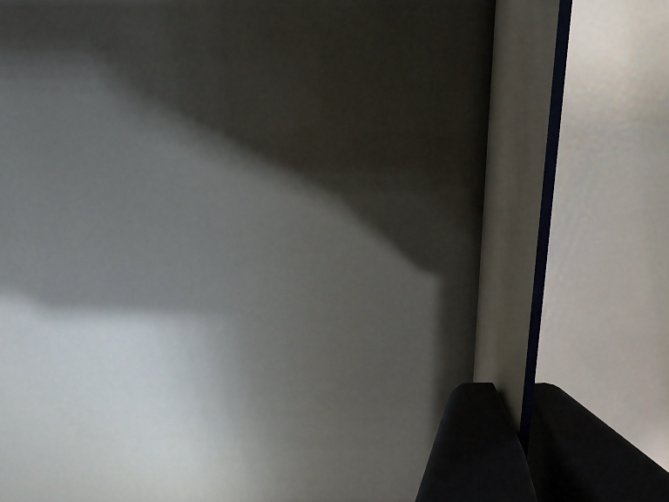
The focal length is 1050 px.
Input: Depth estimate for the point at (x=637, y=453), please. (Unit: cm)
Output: About 6.7 centimetres.
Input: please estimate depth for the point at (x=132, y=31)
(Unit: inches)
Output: About 3.6 inches.
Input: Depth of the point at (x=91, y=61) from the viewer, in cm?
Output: About 9.3 centimetres.
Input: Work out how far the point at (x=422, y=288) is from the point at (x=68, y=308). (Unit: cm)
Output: About 3.6 centimetres.
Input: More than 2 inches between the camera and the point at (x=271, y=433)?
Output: Yes.
